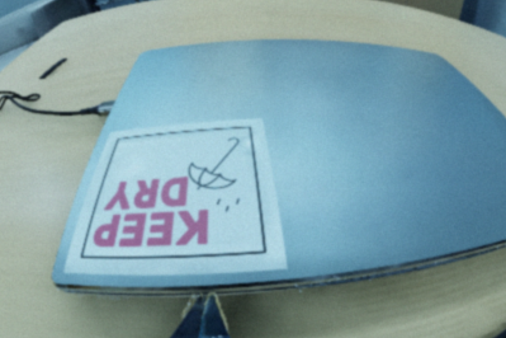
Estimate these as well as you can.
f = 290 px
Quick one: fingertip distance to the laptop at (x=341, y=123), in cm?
12.1 centimeters
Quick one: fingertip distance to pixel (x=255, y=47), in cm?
21.3 centimeters
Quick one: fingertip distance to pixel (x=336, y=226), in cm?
6.1 centimeters
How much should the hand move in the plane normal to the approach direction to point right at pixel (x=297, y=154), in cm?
right: 4.3 centimeters, up: 4.3 centimeters
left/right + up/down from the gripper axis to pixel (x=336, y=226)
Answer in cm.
right: 5.3 centimeters, up: 2.4 centimeters
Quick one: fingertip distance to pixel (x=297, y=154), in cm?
8.3 centimeters
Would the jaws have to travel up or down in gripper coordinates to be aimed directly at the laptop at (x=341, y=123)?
up
